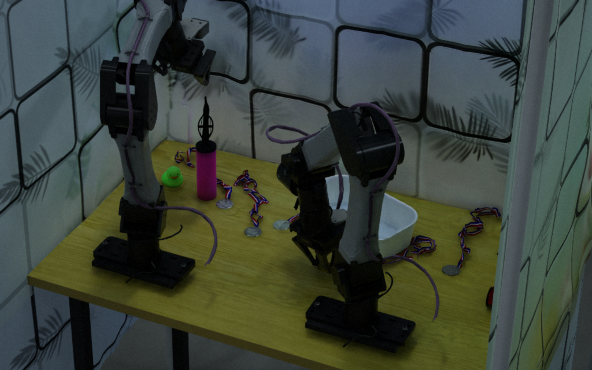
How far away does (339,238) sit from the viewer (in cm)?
276.4

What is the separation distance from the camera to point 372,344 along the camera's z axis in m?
2.636

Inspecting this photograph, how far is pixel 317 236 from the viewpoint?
108.80 inches

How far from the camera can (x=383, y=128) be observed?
2.477 metres

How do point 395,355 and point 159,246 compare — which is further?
point 159,246

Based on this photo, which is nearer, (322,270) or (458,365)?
(458,365)

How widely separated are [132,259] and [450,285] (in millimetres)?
626

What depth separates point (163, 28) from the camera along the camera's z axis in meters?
2.673

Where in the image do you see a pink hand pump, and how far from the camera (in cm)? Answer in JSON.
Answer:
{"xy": [204, 171], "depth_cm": 303.4}

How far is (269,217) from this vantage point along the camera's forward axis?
3.028 metres

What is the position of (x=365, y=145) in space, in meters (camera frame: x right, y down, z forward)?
(0.118, -0.067, 2.445)

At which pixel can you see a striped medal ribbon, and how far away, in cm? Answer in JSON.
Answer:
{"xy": [429, 250], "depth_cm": 292.0}

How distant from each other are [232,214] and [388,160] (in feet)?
2.132

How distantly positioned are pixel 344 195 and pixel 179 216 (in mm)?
353

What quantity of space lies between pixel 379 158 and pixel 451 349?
435 millimetres

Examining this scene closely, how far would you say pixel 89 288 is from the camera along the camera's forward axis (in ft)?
9.192

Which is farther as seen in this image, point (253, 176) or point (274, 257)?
point (253, 176)

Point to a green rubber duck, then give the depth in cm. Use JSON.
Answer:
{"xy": [175, 174], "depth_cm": 310.1}

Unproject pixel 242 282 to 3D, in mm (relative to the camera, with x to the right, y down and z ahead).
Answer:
(-105, 192, 2829)

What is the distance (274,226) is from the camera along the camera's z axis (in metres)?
2.994
